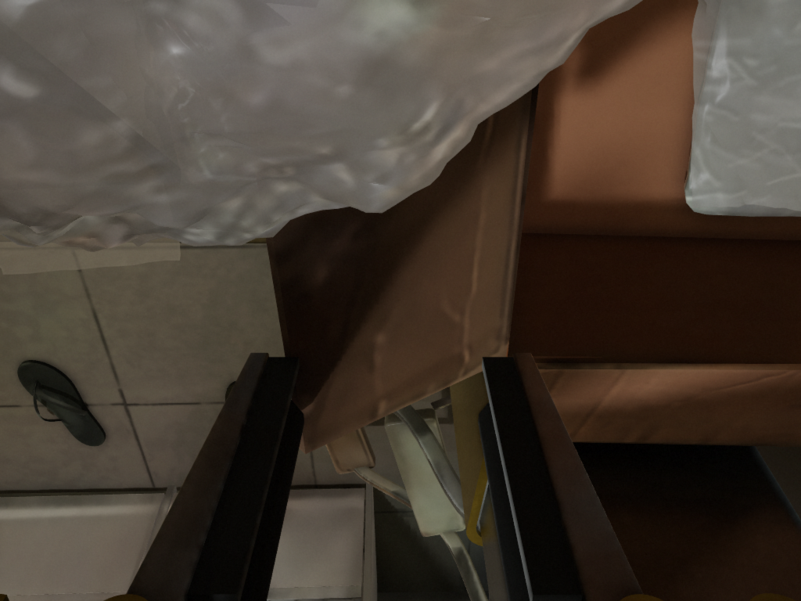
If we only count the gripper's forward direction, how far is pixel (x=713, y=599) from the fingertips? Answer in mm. 56
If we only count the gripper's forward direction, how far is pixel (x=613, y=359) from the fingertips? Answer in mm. 68
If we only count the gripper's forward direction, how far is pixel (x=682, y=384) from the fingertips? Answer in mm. 79
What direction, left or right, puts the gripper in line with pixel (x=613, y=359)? right
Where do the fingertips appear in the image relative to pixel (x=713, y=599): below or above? above
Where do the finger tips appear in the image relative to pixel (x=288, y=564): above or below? above
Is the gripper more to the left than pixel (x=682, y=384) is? yes
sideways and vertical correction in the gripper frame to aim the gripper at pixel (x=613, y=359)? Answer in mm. 82 to the right, 36 down
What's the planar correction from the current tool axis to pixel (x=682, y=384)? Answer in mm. 116 to the right, 54 down
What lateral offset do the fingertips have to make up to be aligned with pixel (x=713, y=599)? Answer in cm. 14.0 to the right
